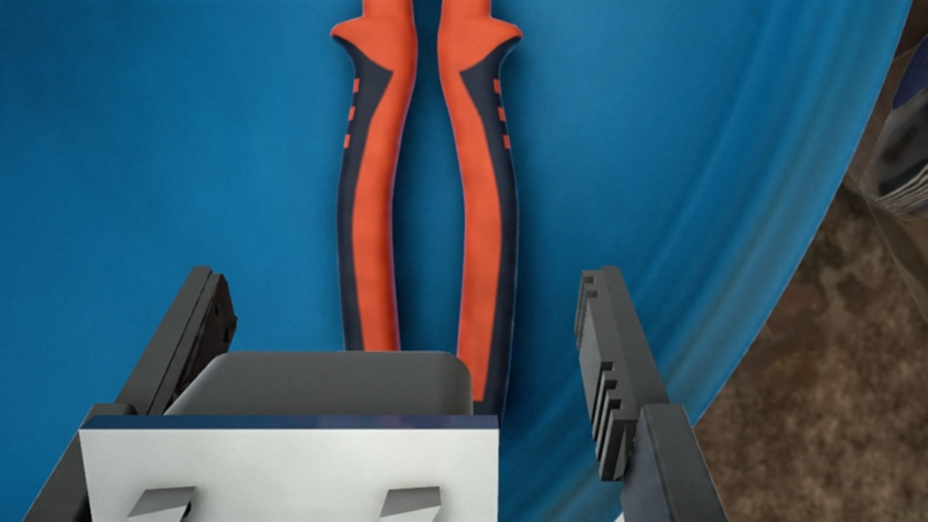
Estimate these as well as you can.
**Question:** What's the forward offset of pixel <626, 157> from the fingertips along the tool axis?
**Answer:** 3in

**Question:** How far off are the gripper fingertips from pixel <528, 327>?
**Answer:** 3in

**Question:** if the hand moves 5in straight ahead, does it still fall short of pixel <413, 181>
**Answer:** no

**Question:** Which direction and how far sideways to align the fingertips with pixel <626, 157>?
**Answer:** 2in right

